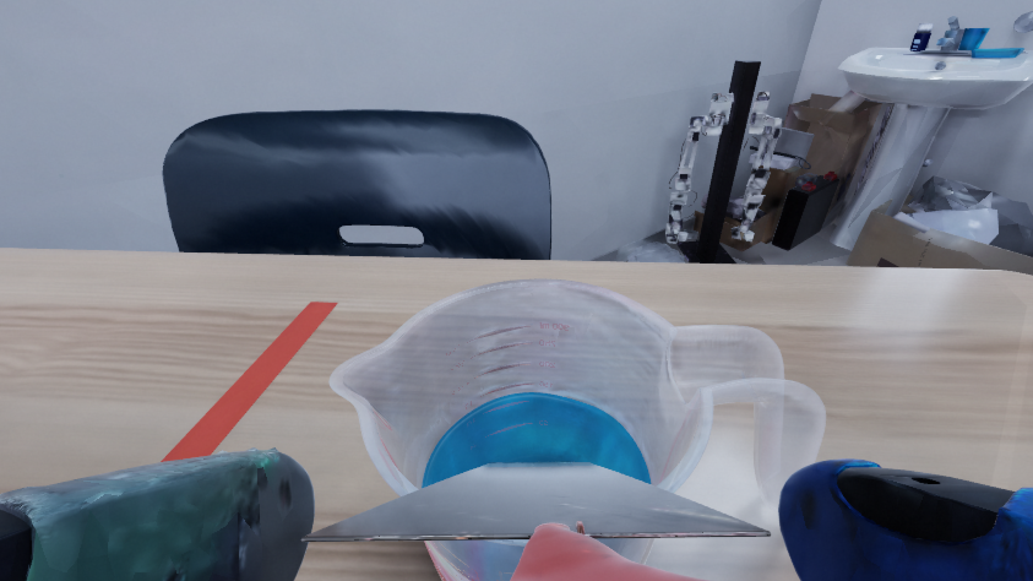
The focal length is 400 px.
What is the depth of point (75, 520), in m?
0.033
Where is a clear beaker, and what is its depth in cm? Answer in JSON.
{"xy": [461, 391], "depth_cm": 15.6}
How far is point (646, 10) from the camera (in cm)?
123.5
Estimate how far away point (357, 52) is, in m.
0.839
